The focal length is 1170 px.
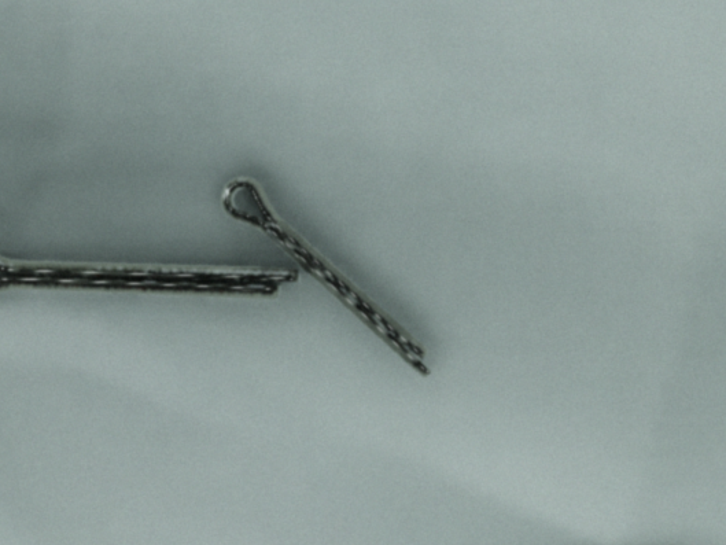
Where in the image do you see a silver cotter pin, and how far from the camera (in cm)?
[72, 269], 16.9 cm

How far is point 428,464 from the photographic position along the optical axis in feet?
0.545

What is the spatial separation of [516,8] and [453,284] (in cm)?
4.0

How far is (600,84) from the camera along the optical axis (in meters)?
0.164

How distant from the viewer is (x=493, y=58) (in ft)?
0.545

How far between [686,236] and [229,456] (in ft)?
0.236

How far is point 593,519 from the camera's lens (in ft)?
0.535

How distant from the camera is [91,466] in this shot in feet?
0.567

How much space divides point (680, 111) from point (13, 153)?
9.7 centimetres

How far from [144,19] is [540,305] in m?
0.071

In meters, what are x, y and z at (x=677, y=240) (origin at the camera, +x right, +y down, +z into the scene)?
(0.044, -0.004, 0.162)

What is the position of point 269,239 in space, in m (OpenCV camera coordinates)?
(-0.013, -0.005, 0.170)

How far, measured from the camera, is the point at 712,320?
162mm

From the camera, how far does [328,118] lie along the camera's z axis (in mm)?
169

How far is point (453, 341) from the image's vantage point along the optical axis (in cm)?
16.6
